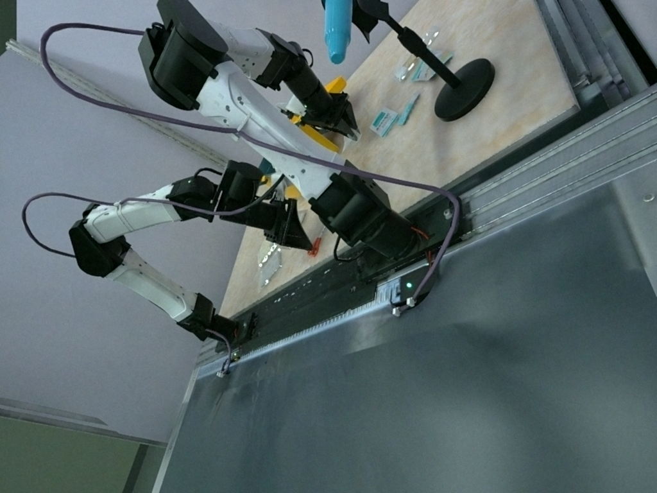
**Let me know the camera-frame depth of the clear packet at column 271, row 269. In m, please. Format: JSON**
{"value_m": 0.989}

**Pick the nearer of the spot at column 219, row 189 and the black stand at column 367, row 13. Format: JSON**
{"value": "black stand at column 367, row 13"}

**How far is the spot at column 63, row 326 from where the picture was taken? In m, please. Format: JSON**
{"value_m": 1.039}

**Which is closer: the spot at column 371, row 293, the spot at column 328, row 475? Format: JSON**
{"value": "spot at column 328, row 475"}

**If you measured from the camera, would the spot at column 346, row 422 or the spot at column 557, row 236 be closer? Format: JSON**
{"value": "spot at column 557, row 236"}

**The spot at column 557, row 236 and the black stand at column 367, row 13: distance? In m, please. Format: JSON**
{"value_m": 0.367}

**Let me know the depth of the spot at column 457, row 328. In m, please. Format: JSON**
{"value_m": 0.427}

